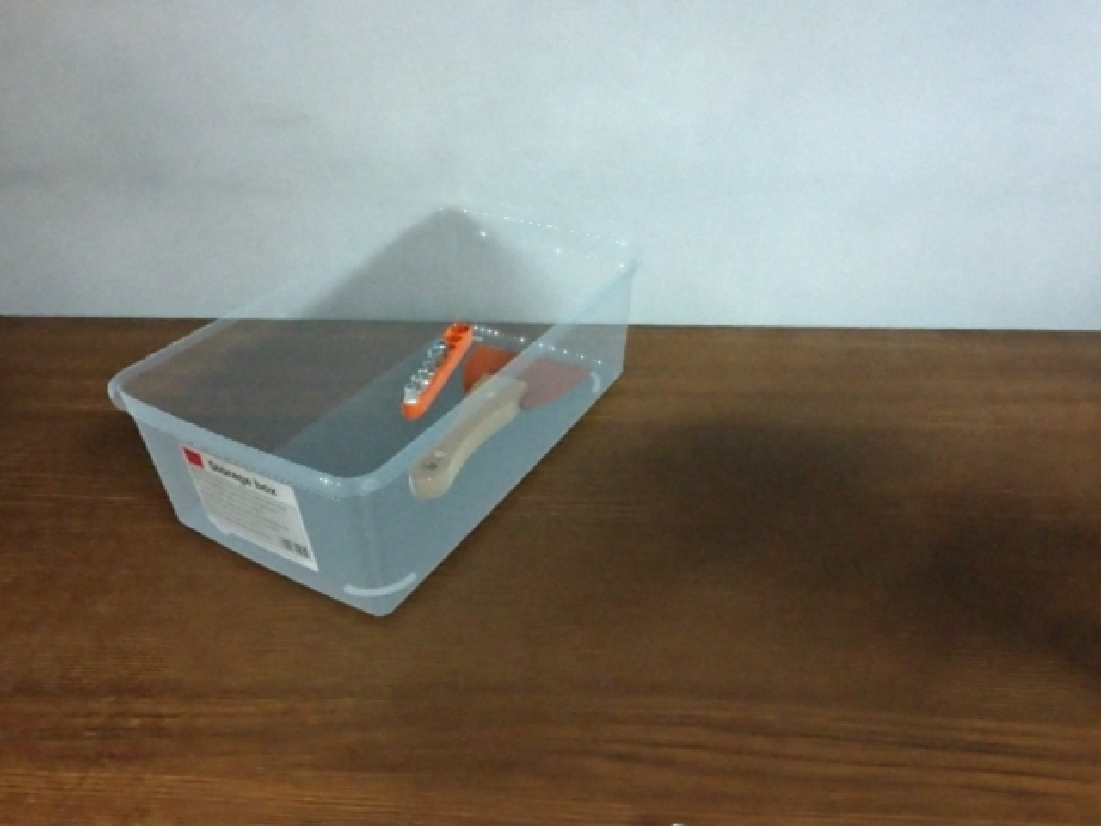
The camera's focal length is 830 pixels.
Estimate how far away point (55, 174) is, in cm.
65.3
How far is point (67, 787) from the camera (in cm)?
35.8
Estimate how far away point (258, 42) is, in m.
0.592
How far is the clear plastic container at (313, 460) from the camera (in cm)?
52.1
